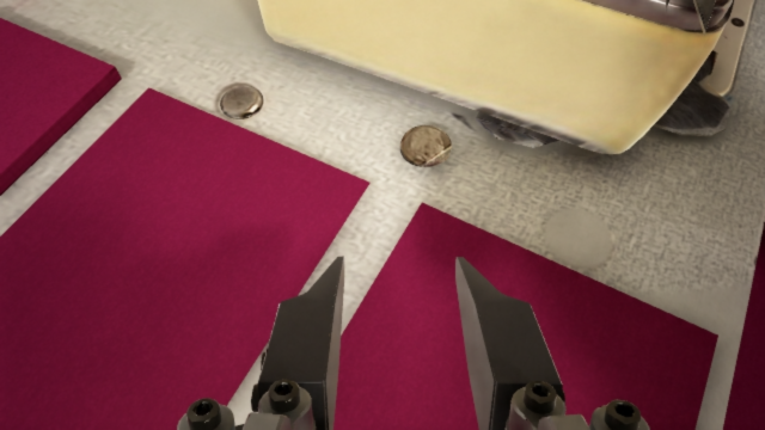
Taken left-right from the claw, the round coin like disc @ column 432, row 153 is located 0.017 meters right.
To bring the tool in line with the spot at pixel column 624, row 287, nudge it right.
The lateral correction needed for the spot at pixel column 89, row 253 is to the left.
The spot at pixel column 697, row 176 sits 0.158 meters from the gripper's fingertips.
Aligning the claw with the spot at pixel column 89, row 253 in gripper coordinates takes 0.121 meters left and 0.028 meters down.
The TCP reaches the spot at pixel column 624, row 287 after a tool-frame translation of 0.088 meters right, 0.037 meters down and 0.044 meters forward.
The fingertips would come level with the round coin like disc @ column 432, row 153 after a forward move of 0.093 meters.
